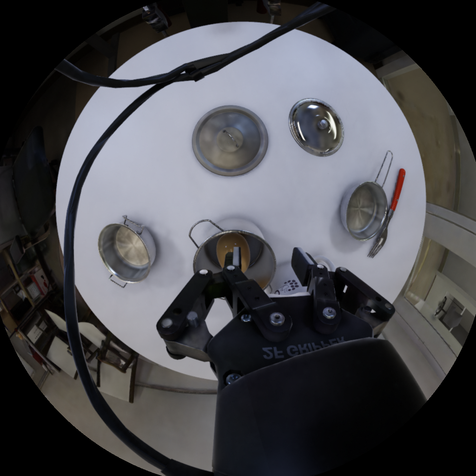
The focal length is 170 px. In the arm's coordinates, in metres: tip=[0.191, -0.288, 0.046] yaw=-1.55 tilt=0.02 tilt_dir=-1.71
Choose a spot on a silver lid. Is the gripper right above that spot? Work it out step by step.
Silver lid: at (304, 125)
Spot straight below the gripper: (255, 227)
Error right in the image ≈ 0.062 m
Error up in the image ≈ 0.151 m
Image right, in the arm's axes = (cos(yaw), sin(yaw)) = (cos(-1.55), sin(-1.55)) = (0.021, -1.000)
Image up, in the arm's axes = (-sin(yaw), cos(yaw)) = (1.000, 0.021)
Move = error right × image right + error up × image up = 0.062 × (0.021, -1.000) + 0.151 × (1.000, 0.021) = (0.152, -0.059) m
Goal = tip + move = (0.191, -0.288) + (0.152, -0.059) = (0.343, -0.347) m
Distance to move = √(0.152² + (-0.059)²) = 0.163 m
Lined up (within 0.02 m)? 0.163 ≥ 0.02, so no
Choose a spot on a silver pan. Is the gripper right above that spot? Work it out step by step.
Silver pan: at (362, 199)
Spot straight below the gripper: (255, 227)
Error right in the image ≈ 0.185 m
Error up in the image ≈ 0.056 m
Image right, in the arm's axes = (cos(yaw), sin(yaw)) = (cos(-1.55), sin(-1.55)) = (0.021, -1.000)
Image up, in the arm's axes = (-sin(yaw), cos(yaw)) = (1.000, 0.021)
Move = error right × image right + error up × image up = 0.185 × (0.021, -1.000) + 0.056 × (1.000, 0.021) = (0.060, -0.184) m
Goal = tip + move = (0.191, -0.288) + (0.060, -0.184) = (0.251, -0.472) m
Distance to move = √(0.060² + (-0.184)²) = 0.194 m
Lined up (within 0.02 m)? 0.194 ≥ 0.02, so no
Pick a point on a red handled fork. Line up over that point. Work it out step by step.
Red handled fork: at (382, 241)
Spot straight below the gripper: (255, 227)
Error right in the image ≈ 0.256 m
Error up in the image ≈ -0.015 m
Image right, in the arm's axes = (cos(yaw), sin(yaw)) = (cos(-1.55), sin(-1.55)) = (0.021, -1.000)
Image up, in the arm's axes = (-sin(yaw), cos(yaw)) = (1.000, 0.021)
Move = error right × image right + error up × image up = 0.256 × (0.021, -1.000) + (-0.015) × (1.000, 0.021) = (-0.010, -0.256) m
Goal = tip + move = (0.191, -0.288) + (-0.010, -0.256) = (0.181, -0.544) m
Distance to move = √((-0.010)² + (-0.256)²) = 0.256 m
Lined up already (within 0.02 m)? 0.256 ≥ 0.02, so no
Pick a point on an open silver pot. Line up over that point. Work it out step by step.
Open silver pot: at (115, 245)
Spot straight below the gripper: (255, 227)
Error right in the image ≈ -0.239 m
Error up in the image ≈ -0.031 m
Image right, in the arm's axes = (cos(yaw), sin(yaw)) = (cos(-1.55), sin(-1.55)) = (0.021, -1.000)
Image up, in the arm's axes = (-sin(yaw), cos(yaw)) = (1.000, 0.021)
Move = error right × image right + error up × image up = -0.239 × (0.021, -1.000) + (-0.031) × (1.000, 0.021) = (-0.036, 0.238) m
Goal = tip + move = (0.191, -0.288) + (-0.036, 0.238) = (0.155, -0.050) m
Distance to move = √((-0.036)² + 0.238²) = 0.241 m
Lined up already (within 0.02 m)? 0.241 ≥ 0.02, so no
